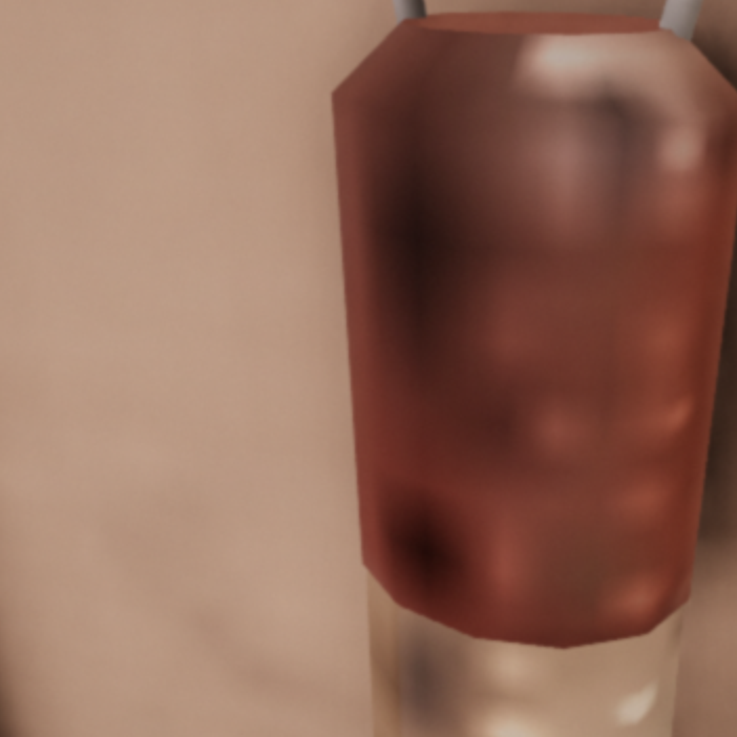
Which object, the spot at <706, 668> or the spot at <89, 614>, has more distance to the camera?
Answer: The spot at <89, 614>
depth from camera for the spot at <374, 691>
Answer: Around 3.1 in
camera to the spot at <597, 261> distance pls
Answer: Around 2.1 in
